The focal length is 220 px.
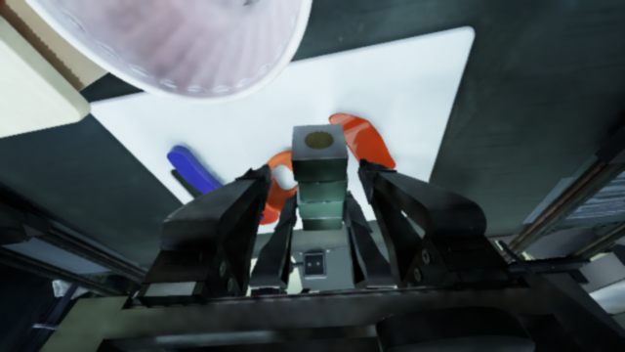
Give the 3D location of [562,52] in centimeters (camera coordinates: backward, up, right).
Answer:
(-19.5, 10.9, 22.1)

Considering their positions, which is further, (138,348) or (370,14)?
(370,14)

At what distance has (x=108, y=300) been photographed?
65 millimetres

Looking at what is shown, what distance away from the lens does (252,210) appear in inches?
4.95

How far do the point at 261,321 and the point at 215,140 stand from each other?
228 millimetres

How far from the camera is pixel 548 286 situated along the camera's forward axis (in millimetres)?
65

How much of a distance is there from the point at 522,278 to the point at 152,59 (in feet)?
0.555

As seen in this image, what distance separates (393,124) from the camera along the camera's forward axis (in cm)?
24.0

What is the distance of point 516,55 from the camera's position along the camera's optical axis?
0.644 ft

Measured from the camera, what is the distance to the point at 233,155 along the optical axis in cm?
26.8

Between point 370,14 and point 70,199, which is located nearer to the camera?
point 370,14

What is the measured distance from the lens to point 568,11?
17.4 centimetres

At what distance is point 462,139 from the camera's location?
0.264 metres

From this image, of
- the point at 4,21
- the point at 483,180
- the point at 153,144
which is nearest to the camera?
the point at 4,21

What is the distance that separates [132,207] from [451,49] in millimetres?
461

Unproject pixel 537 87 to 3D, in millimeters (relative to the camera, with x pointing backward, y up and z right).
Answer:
(-219, 88, 223)

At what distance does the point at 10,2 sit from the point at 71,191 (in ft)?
1.061

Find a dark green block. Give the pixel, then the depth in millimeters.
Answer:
(310,189), 156 millimeters
